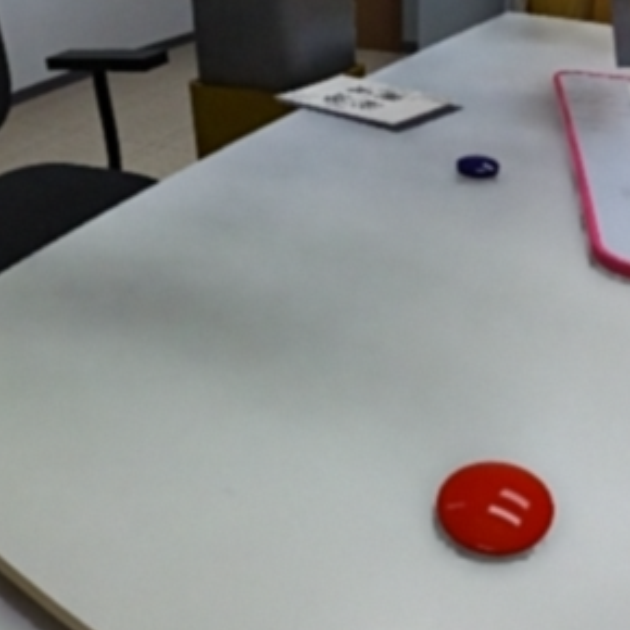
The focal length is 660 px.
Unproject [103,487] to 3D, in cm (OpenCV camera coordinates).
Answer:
(-7.6, 6.3, 22.4)

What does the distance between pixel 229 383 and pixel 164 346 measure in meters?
0.042

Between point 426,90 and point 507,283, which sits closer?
point 507,283

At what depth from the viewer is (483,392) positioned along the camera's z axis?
25.7 centimetres

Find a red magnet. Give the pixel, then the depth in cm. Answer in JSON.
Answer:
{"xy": [507, 502], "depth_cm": 19.8}

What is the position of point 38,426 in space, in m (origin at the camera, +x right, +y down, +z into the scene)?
(-0.112, 0.047, 0.250)

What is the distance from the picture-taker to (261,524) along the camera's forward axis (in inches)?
8.27

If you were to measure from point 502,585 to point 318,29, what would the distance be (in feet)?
1.992

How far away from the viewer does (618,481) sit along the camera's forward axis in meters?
0.212

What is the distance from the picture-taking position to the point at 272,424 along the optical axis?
0.817ft

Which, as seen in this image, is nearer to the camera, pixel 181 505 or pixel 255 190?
pixel 181 505

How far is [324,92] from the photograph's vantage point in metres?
0.602

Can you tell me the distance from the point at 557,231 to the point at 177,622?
29.3cm

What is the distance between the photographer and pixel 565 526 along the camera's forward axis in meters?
0.199

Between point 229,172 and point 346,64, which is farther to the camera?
point 346,64

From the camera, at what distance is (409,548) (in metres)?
0.199

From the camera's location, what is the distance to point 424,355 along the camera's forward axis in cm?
27.8

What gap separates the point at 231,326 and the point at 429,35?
3.621 ft
